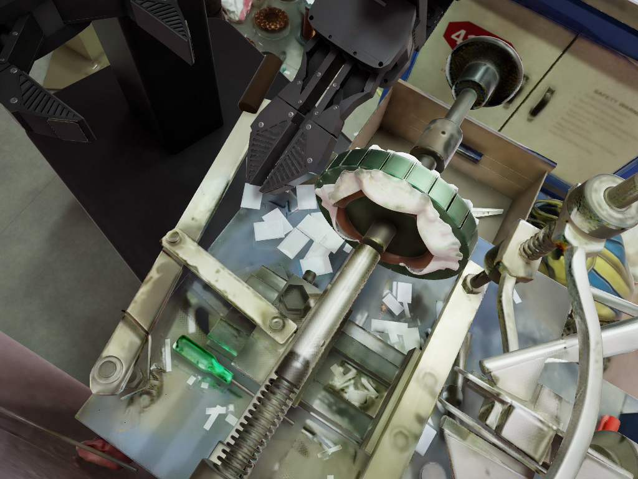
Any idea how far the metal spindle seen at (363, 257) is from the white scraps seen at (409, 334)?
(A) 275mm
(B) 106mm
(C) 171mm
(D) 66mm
C
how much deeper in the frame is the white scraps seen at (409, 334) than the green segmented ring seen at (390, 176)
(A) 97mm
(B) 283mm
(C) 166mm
C
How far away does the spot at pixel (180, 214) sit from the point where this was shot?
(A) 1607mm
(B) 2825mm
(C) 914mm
C
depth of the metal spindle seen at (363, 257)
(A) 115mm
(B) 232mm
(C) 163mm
B
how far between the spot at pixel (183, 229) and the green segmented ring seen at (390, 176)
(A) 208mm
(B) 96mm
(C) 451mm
A
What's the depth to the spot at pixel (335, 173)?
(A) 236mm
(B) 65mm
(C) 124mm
A
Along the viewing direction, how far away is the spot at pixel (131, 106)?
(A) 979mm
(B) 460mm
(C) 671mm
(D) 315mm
A
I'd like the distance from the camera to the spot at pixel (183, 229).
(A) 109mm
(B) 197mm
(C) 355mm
C
